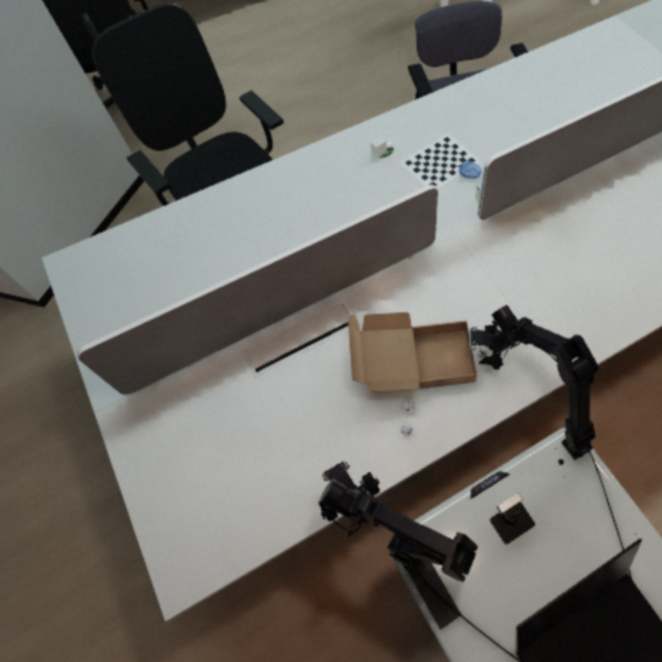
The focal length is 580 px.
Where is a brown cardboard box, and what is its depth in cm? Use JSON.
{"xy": [448, 358], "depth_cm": 194.8}
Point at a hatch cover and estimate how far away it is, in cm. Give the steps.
Location: (290, 343)
Opposite edges: (251, 359), (346, 312)
Size in pixels = sqrt((346 - 251)^2 + (359 - 312)^2) = 106 px
True size: about 36.6 cm
Distance = focal length * true size / size in pixels = 580 * 36.6 / 106 = 200.3 cm
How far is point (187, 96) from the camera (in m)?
2.609
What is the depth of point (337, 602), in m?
2.270
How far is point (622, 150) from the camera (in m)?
2.362
